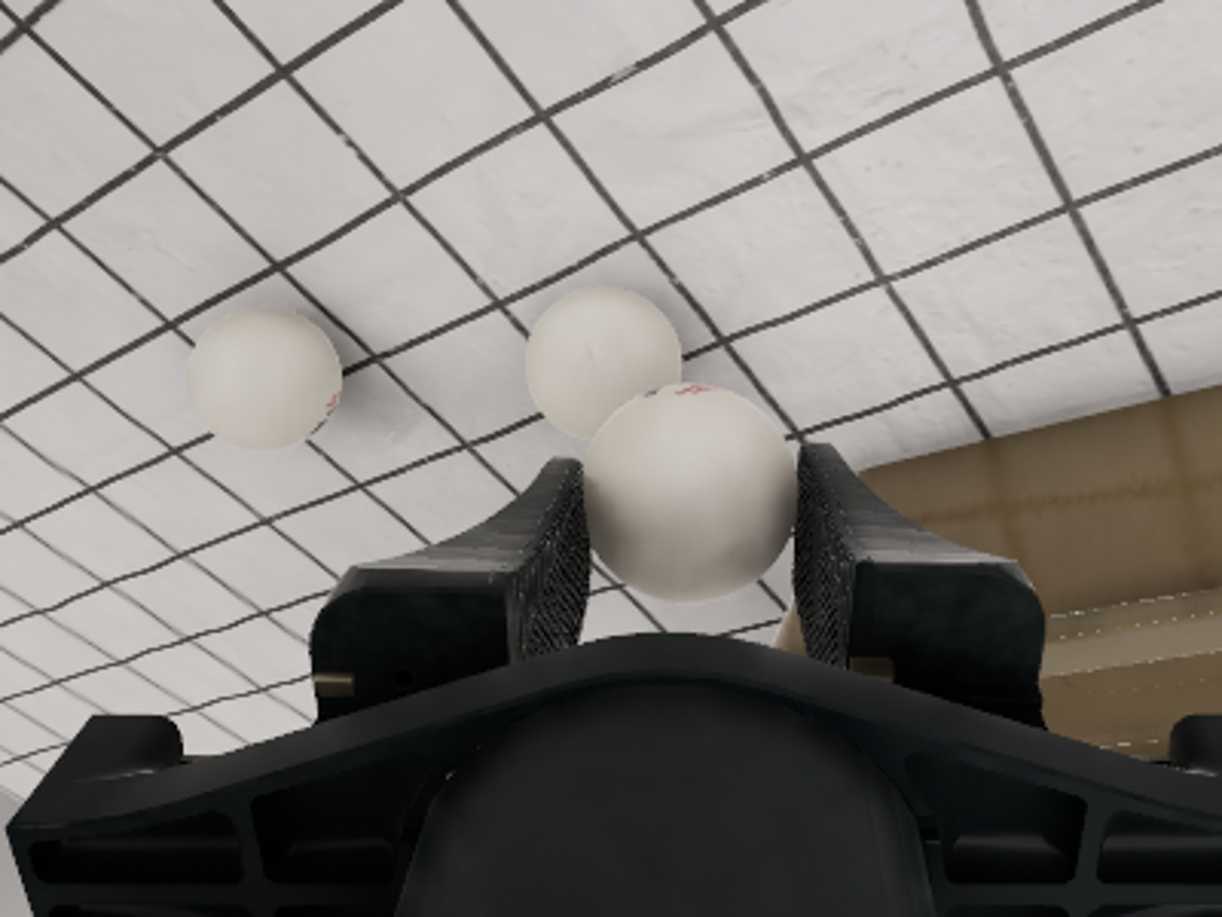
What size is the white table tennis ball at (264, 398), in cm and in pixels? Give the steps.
Physical span ~ 3.9 cm
Edges: (264, 306), (264, 452)
Span in the image = 452 - 306 = 146 px
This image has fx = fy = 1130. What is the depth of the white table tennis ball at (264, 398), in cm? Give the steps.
Distance = focal length * physical span / span in the image = 1130 * 3.9 / 146 = 30.2 cm
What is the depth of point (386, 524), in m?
0.383
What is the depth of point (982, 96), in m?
0.243
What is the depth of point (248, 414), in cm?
29.3
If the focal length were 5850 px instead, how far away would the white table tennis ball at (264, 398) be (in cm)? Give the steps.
Distance = focal length * physical span / span in the image = 5850 * 3.9 / 146 = 156.3 cm
